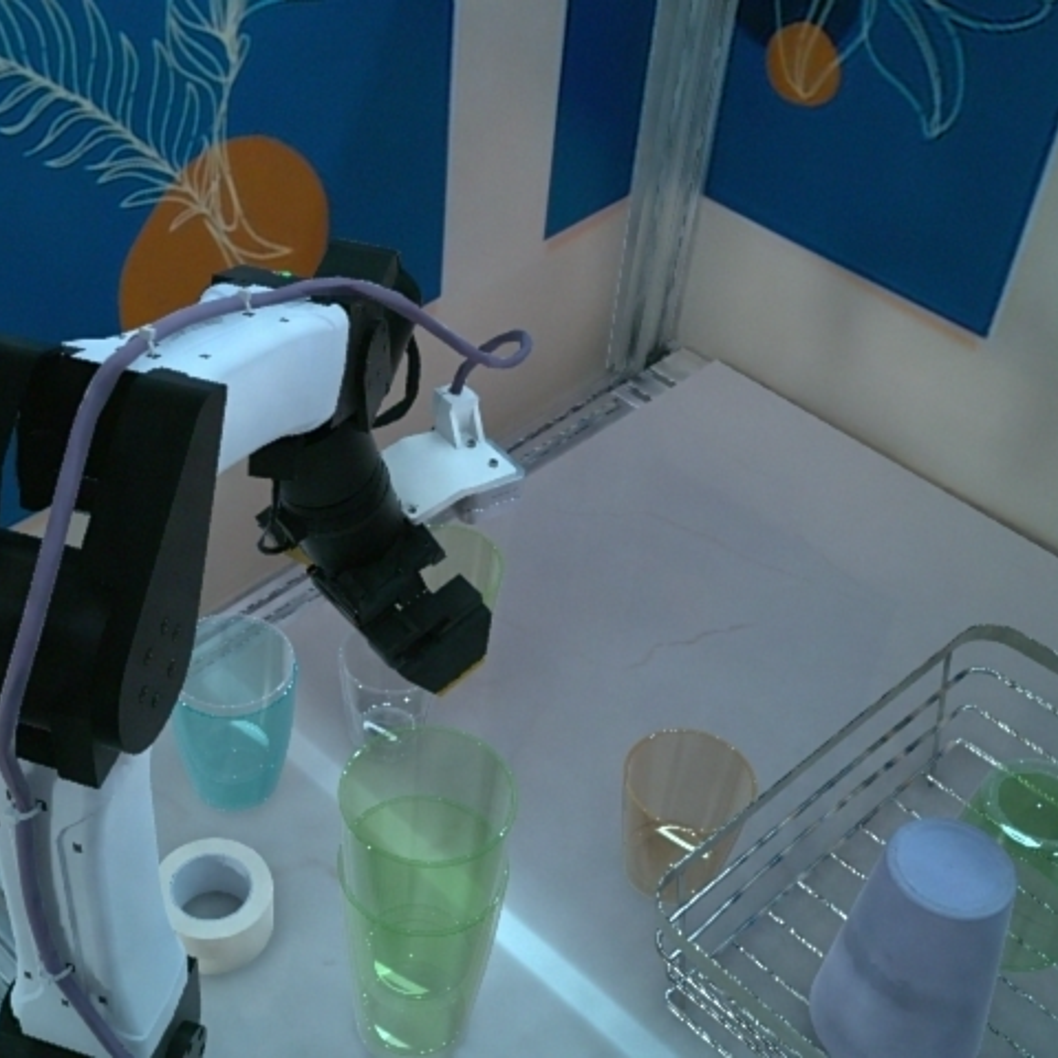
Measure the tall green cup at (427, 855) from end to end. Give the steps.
Physical size ≈ 9.5 cm
Edges: (427, 725), (427, 929)
Apparent size = 929 − 725 = 204 px
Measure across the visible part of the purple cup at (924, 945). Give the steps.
Physical size ≈ 7.5 cm
Edges: (842, 926), (1000, 963)
Apparent size = √((1000 − 842)² + (963 − 926)²) = 162 px
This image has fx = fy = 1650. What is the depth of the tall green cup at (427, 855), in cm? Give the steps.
Distance = focal length × physical size / apparent size = 1650 × 9.5 / 204 = 76.8 cm
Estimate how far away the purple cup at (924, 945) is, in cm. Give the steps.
Distance = focal length × physical size / apparent size = 1650 × 7.5 / 162 = 76.4 cm
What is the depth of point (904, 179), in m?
1.144
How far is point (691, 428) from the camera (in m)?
1.279
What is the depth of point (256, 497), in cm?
113.8
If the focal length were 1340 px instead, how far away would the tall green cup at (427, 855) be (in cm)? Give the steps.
Distance = focal length × physical size / apparent size = 1340 × 9.5 / 204 = 62.4 cm
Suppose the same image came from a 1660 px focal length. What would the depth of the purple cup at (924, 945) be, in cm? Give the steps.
Distance = focal length × physical size / apparent size = 1660 × 7.5 / 162 = 76.9 cm
